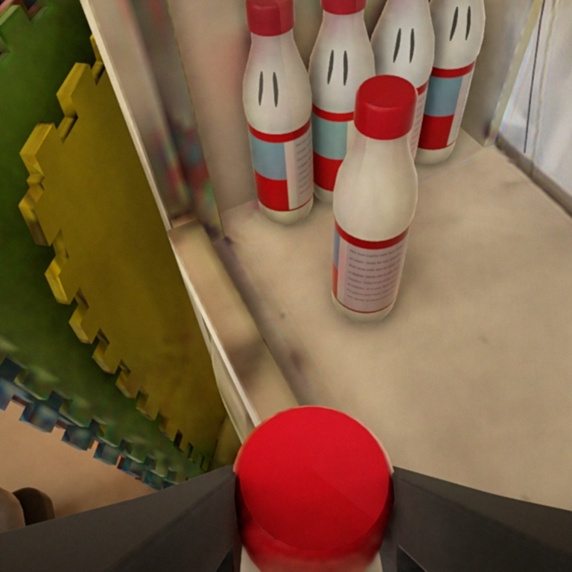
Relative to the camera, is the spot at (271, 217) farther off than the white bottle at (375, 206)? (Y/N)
Y
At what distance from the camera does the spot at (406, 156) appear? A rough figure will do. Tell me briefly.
Maybe 22 cm.
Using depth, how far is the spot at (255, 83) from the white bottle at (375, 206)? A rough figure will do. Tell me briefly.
Approximately 11 cm.
